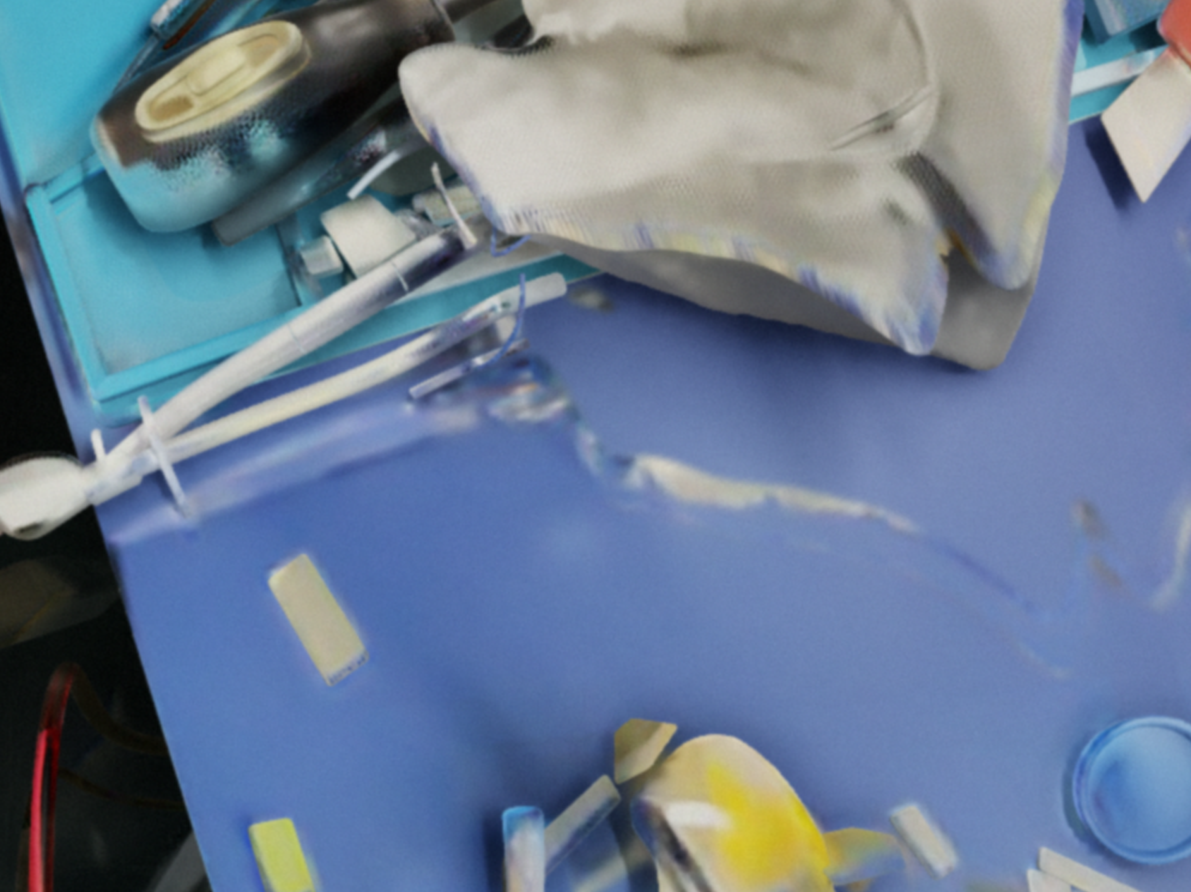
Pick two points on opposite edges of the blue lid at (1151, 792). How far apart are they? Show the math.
Physical size ≈ 3.0 cm
Opposite edges: (1151, 715), (1151, 864)
Size in pixels = 864 - 715 = 149 px
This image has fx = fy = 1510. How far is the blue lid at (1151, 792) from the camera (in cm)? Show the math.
Depth = focal length · physical size / size in pixels = 1510 · 3.0 / 149 = 30.4 cm
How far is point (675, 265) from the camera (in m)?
0.281
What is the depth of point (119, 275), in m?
0.308
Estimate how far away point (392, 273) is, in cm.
29.5
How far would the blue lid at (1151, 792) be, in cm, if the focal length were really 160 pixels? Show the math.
Depth = focal length · physical size / size in pixels = 160 · 3.0 / 149 = 3.2 cm
